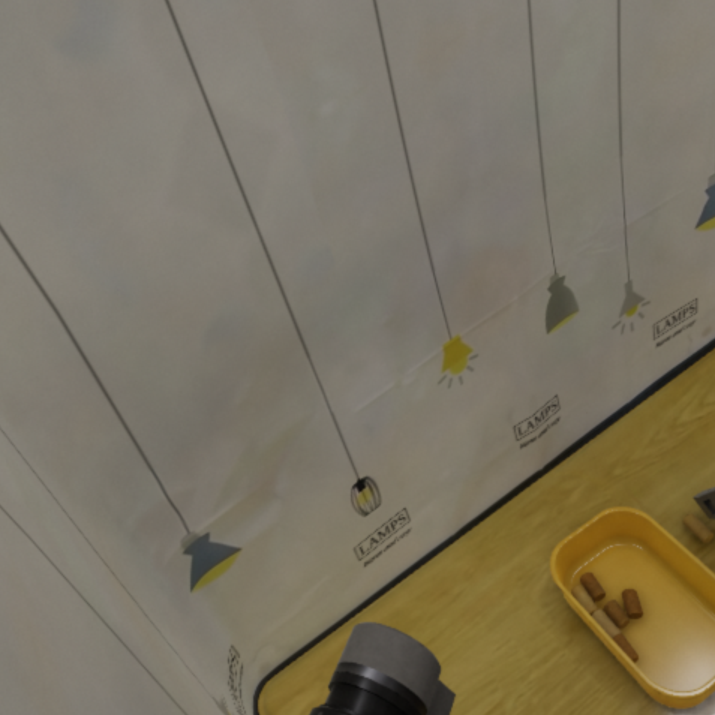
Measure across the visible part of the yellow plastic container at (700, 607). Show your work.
Physical size ≈ 17.3 cm
Edge pixels: (605, 645), (701, 560)
Size in the image = √((701 - 605)² + (645 - 560)²) = 128 px
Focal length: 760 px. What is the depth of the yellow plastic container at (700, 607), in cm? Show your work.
Depth = focal length × physical size / size in the image = 760 × 17.3 / 128 = 102.7 cm
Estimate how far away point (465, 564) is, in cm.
114.1
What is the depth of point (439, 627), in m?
1.079
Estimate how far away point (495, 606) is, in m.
1.082
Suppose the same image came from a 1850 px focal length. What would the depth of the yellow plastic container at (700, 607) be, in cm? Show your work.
Depth = focal length × physical size / size in the image = 1850 × 17.3 / 128 = 250.0 cm
